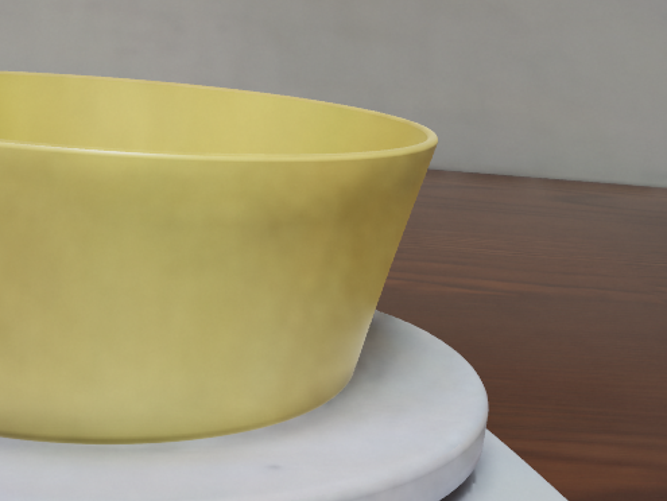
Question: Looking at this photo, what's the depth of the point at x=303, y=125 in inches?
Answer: 10.3 inches

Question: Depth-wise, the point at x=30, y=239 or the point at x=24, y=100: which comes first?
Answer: the point at x=30, y=239

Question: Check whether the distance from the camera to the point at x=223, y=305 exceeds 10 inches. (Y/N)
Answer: N

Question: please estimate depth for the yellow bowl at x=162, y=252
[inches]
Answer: 6.6 inches

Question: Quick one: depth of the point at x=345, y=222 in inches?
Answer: 7.2 inches

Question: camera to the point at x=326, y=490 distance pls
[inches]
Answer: 6.8 inches

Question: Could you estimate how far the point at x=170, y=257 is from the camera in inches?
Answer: 6.7 inches

